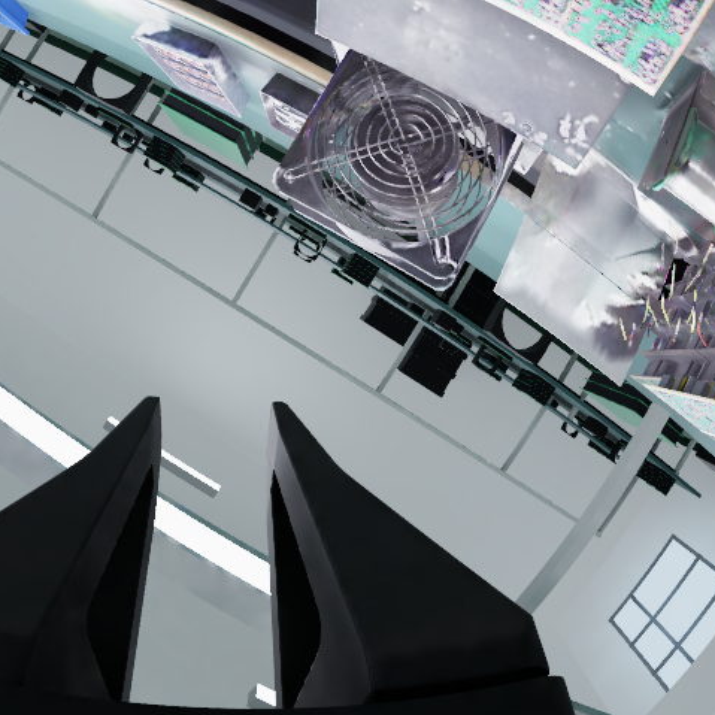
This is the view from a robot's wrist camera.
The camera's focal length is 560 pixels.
Q: In terms of distance from the camera, does the spot at pixel 175,553 exceed the grey fan @ 408,181? Write 1 for yes and 0 for no.
A: 1
Q: In terms of distance from the camera, does the spot at pixel 155,527 exceed the spot at pixel 378,148? Write 1 for yes and 0 for no.
A: 1
Q: In terms of distance from the camera, does the spot at pixel 673,111 exceed the spot at pixel 70,512? Write 1 for yes and 0 for no.
A: 1
Q: In terms of distance from the camera, does the spot at pixel 696,105 exceed the spot at pixel 285,629? Write 1 for yes and 0 for no.
A: 1
Q: Based on this photo, what's the distance between the grey fan @ 408,181 and the spot at pixel 696,105 in centimetres?
A: 28.1 cm
Q: Using depth, how far is the spot at pixel 155,527 from the spot at pixel 175,553 in centimetres?
A: 3.8 cm
Q: how far is the spot at pixel 285,629 from the spot at pixel 673,111 in real life
Answer in centimetres.
A: 51.7 cm
